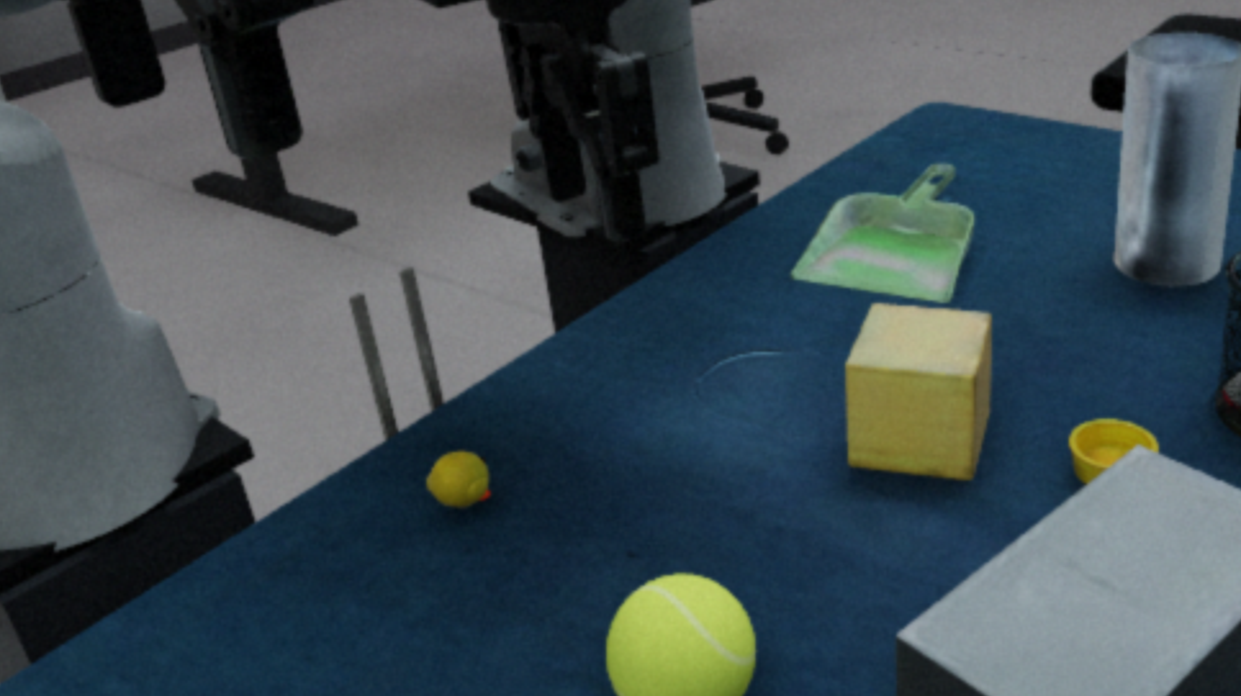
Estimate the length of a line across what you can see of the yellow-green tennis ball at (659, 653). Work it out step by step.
Real size ≈ 6.4 cm
Endpoints: (607, 653), (755, 653)
Apparent size = 755 − 607 = 148 px
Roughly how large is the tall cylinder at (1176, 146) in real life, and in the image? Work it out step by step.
Real size ≈ 17.8 cm
Endpoints: (1161, 284), (1189, 34)
Apparent size = √((1189 − 1161)² + (284 − 34)²) = 252 px
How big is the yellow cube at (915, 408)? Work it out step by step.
Real size ≈ 9.6 cm
Endpoints: (910, 472), (924, 308)
Apparent size = √((924 − 910)² + (472 − 308)²) = 165 px
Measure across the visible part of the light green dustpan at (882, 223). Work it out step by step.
Real size ≈ 11.4 cm
Endpoints: (827, 215), (970, 237)
Apparent size = √((970 − 827)² + (237 − 215)²) = 145 px
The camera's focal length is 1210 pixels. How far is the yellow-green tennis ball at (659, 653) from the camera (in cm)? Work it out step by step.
Depth = focal length × real size ÷ apparent size = 1210 × 6.4 ÷ 148 = 52.3 cm
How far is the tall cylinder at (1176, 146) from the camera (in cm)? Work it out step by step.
Depth = focal length × real size ÷ apparent size = 1210 × 17.8 ÷ 252 = 85.5 cm
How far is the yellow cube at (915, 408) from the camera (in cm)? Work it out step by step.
Depth = focal length × real size ÷ apparent size = 1210 × 9.6 ÷ 165 = 70.4 cm
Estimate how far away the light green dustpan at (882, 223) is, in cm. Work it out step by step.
Depth = focal length × real size ÷ apparent size = 1210 × 11.4 ÷ 145 = 95.1 cm
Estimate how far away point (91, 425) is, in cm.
68.0
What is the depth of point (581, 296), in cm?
106.9
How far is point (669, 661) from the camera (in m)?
0.504
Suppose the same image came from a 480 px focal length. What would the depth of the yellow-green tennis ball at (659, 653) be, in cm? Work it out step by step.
Depth = focal length × real size ÷ apparent size = 480 × 6.4 ÷ 148 = 20.8 cm
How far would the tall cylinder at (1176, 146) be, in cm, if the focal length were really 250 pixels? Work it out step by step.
Depth = focal length × real size ÷ apparent size = 250 × 17.8 ÷ 252 = 17.7 cm
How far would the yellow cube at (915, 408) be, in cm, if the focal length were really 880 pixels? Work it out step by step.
Depth = focal length × real size ÷ apparent size = 880 × 9.6 ÷ 165 = 51.2 cm
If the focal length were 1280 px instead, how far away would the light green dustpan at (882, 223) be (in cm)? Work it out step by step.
Depth = focal length × real size ÷ apparent size = 1280 × 11.4 ÷ 145 = 100.6 cm
